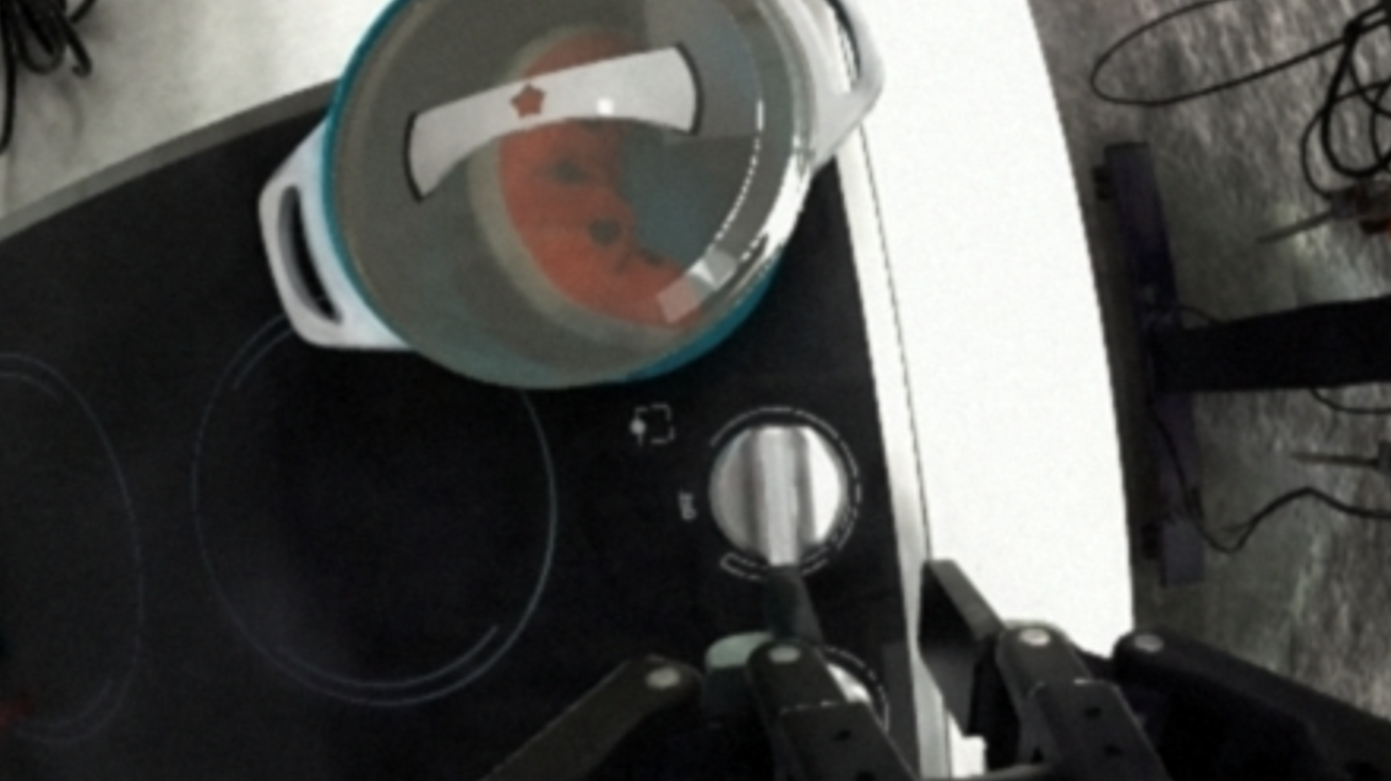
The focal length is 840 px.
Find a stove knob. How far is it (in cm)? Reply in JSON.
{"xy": [779, 466], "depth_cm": 23.2}
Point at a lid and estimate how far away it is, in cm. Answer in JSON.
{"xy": [614, 96], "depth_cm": 15.4}
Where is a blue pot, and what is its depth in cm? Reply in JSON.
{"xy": [330, 264], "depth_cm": 17.9}
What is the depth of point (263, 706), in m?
0.272
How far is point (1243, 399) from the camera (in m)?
1.071
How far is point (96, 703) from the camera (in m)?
0.281
